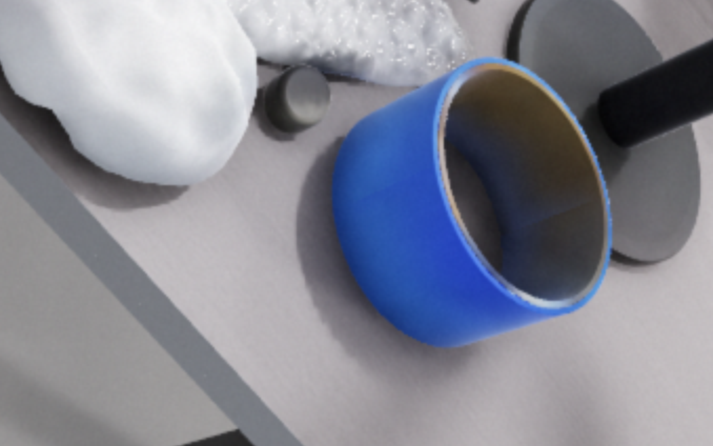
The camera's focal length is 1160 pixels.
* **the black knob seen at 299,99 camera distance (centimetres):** 33.4
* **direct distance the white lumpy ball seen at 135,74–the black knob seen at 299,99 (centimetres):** 6.8
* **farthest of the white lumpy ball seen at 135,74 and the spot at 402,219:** spot at 402,219
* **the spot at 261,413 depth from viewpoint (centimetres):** 31.1
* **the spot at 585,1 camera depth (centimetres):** 46.4
